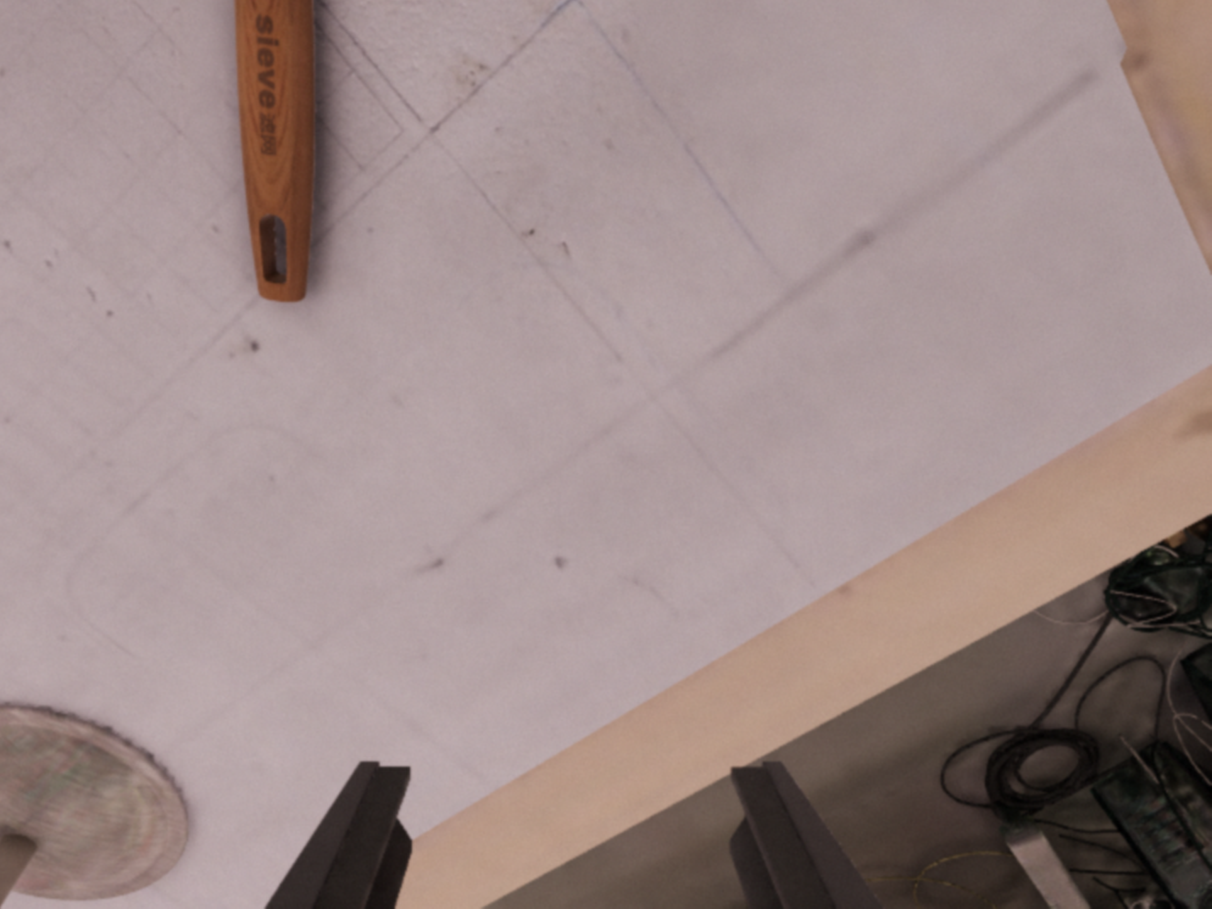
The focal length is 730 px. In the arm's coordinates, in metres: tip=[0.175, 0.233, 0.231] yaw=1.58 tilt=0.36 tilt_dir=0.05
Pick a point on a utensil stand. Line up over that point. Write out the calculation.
Utensil stand: pixel (21, 789)
Going straight down, the gripper lands at: (561, 498)
Gap right in the picture: about -0.260 m
Gap up in the picture: about -0.149 m
Picture right, in the arm's axes = (cos(yaw), sin(yaw)) = (cos(1.58), sin(1.58)) = (-0.009, 1.000)
Picture up, in the arm's axes = (-sin(yaw), cos(yaw)) = (-1.000, -0.009)
Move = gap right * picture right + gap up * picture up = -0.260 * (-0.009, 1.000) + (-0.149) * (-1.000, -0.009) = (0.151, -0.259) m
Target = tip + move = (0.175, 0.233) + (0.151, -0.259) = (0.326, -0.026) m
Length of the move = sqrt(0.151^2 + (-0.259)^2) = 0.300 m
Lined up before moving (within 0.02 m)? 0.300 >= 0.02, so no
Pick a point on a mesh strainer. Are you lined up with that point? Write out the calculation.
Mesh strainer: pixel (278, 0)
Going straight down, the gripper lands at: (561, 498)
Gap right in the picture: about -0.081 m
Gap up in the picture: about 0.180 m
Picture right, in the arm's axes = (cos(yaw), sin(yaw)) = (cos(1.58), sin(1.58)) = (-0.009, 1.000)
Picture up, in the arm's axes = (-sin(yaw), cos(yaw)) = (-1.000, -0.009)
Move = gap right * picture right + gap up * picture up = -0.081 * (-0.009, 1.000) + 0.180 * (-1.000, -0.009) = (-0.179, -0.083) m
Target = tip + move = (0.175, 0.233) + (-0.179, -0.083) = (-0.004, 0.150) m
Length of the move = sqrt((-0.179)^2 + (-0.083)^2) = 0.197 m
Lined up (within 0.02 m)? 0.197 >= 0.02, so no
